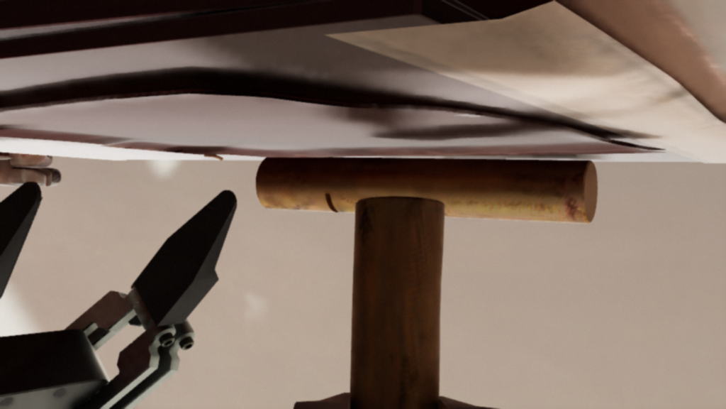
[INFO] depth to the spot at column 209, row 125: 20.5 cm
[INFO] distance the thin flat sheet seen at column 399, row 134 to the spot at column 425, row 150: 5.1 cm
[INFO] z offset the spot at column 425, row 150 from the thin flat sheet seen at column 399, row 134: 5.0 cm
[INFO] depth at the spot at column 215, row 141: 26.9 cm
[INFO] estimated depth of the spot at column 366, row 240: 21.3 cm
[INFO] the spot at column 422, row 295 camera depth: 21.0 cm
[INFO] the spot at column 135, row 306 camera distance: 32.1 cm
